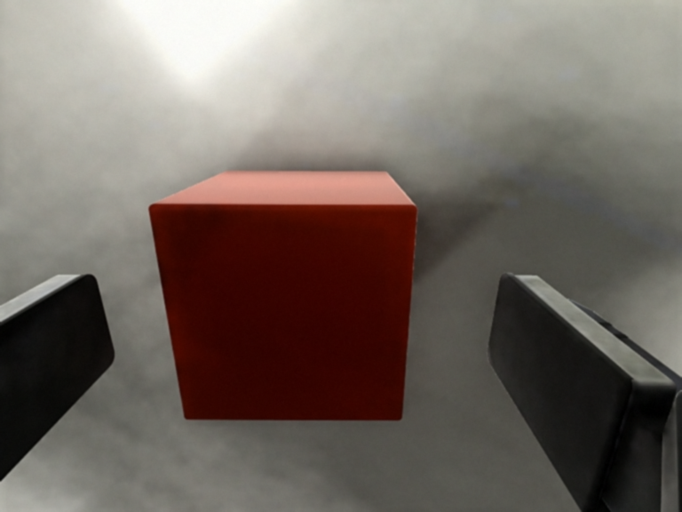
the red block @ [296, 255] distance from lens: 7.1 cm
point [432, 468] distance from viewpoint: 15.5 cm
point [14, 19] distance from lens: 10.1 cm
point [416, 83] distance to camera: 10.6 cm
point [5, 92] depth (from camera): 10.7 cm
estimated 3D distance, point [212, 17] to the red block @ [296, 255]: 7.5 cm
